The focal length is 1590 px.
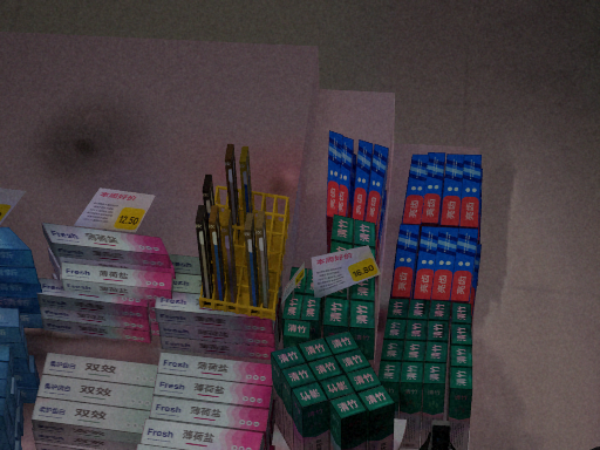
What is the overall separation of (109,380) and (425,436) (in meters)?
0.66

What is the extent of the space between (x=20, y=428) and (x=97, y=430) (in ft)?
0.64

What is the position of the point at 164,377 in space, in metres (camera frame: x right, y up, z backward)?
(-0.261, -0.295, -3.068)

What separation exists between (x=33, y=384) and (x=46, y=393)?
9.0cm

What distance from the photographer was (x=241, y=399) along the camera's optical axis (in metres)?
3.03

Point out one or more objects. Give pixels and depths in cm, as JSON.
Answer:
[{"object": "toothbrush pack", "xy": [219, 274], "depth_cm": 296.3}, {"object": "white carton", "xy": [102, 390], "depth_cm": 311.4}, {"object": "green carton", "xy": [293, 356], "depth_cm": 298.5}, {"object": "white-pink carton", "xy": [211, 395], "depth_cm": 303.5}]

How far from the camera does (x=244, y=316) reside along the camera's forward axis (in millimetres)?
3011

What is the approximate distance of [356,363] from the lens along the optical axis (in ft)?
9.74

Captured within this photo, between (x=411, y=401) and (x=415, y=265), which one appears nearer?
(x=411, y=401)

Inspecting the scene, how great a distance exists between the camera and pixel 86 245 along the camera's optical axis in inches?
120.21

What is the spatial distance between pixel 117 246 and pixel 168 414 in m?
0.33

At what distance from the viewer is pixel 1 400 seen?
9.894 feet

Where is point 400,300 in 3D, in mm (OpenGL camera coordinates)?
(207, -156, -3292)

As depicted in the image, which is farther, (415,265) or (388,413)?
(415,265)

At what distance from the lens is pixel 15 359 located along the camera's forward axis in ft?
10.29

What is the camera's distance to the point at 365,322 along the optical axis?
303.7cm

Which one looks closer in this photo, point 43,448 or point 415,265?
point 43,448

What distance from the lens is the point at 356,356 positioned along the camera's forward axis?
9.780 feet
